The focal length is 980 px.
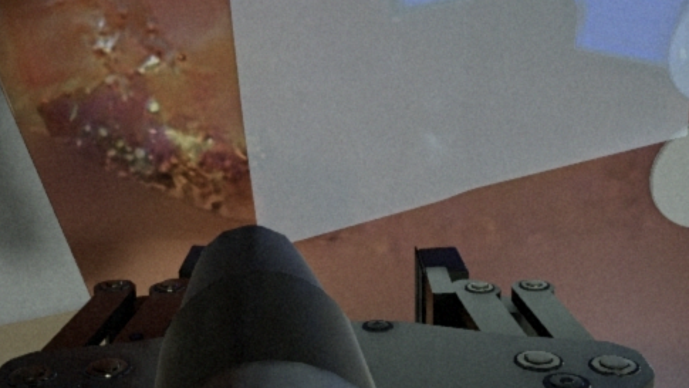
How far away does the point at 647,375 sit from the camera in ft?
0.433

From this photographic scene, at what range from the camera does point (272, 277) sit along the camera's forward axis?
0.041 metres

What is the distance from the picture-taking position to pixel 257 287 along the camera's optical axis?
0.128 ft

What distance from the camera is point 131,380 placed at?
13.3 centimetres

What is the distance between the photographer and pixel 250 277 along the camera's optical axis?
40 millimetres

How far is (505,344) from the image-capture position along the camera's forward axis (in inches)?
5.61

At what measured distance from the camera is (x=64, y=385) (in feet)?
0.428

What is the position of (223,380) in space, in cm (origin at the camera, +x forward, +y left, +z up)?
(3.1, 0.4, -0.6)

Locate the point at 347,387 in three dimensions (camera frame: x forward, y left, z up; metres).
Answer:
(0.031, 0.000, -0.006)

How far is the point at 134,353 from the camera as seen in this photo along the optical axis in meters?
0.141

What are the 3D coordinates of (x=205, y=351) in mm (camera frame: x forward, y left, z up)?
(34, 5, -5)

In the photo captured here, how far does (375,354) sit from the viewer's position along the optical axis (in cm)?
14.0
